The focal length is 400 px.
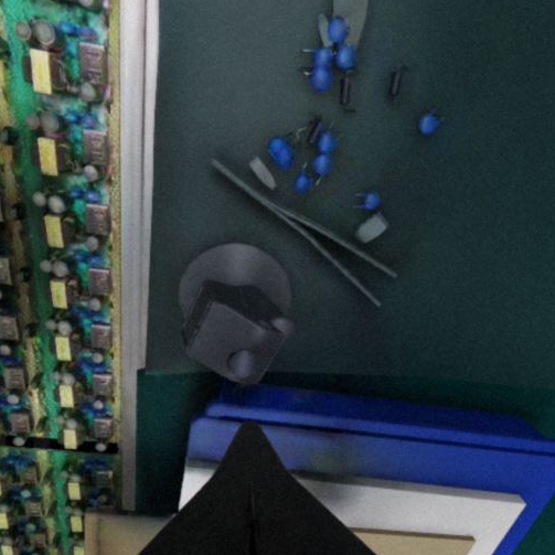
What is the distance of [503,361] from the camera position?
225 mm

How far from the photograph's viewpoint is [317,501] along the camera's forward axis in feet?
0.206

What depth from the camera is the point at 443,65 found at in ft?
0.574

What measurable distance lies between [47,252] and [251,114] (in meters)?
0.116

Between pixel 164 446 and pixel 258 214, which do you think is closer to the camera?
pixel 258 214

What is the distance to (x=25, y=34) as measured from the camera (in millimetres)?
159

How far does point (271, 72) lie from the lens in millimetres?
169

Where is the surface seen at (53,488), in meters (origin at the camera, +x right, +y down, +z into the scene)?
(-0.148, 0.139, 0.241)

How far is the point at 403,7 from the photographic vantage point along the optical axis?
0.167 metres

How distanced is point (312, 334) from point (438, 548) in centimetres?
13.7

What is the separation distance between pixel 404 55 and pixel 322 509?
0.560ft

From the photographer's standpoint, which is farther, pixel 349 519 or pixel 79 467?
pixel 79 467

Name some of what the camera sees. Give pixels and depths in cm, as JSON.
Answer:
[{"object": "dark grey round-based mount", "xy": [226, 306], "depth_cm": 15.0}, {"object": "thin grey tweezers", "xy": [286, 212], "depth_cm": 17.6}]

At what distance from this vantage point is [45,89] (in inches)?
6.47

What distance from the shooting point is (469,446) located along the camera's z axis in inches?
7.76

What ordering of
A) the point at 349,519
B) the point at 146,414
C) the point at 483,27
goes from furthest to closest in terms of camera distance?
1. the point at 146,414
2. the point at 349,519
3. the point at 483,27

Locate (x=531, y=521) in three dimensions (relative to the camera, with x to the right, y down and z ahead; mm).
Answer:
(145, 140, 219)

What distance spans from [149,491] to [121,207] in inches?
6.85
